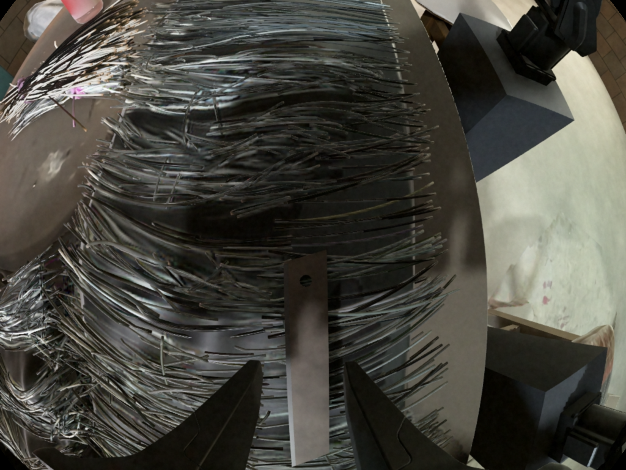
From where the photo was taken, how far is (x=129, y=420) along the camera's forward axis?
0.354 feet

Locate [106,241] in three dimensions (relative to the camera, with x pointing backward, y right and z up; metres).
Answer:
(-0.112, -0.113, -0.004)

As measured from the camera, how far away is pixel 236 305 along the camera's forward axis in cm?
10.8

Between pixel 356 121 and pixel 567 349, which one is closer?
pixel 356 121

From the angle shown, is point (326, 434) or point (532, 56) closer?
point (326, 434)

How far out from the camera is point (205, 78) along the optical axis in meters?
0.14

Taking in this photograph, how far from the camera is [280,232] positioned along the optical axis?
13.1 cm

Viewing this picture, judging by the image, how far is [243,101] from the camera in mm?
139

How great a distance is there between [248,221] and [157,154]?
3.06 inches

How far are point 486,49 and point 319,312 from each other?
314 millimetres

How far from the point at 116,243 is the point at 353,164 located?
13.7 centimetres

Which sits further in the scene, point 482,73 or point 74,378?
point 482,73

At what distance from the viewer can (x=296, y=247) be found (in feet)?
0.43

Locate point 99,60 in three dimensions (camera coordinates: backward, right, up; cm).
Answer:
(-13.2, -17.9, 14.6)

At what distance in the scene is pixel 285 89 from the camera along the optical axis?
136 mm

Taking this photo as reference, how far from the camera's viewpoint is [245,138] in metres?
0.13

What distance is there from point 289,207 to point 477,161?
356mm
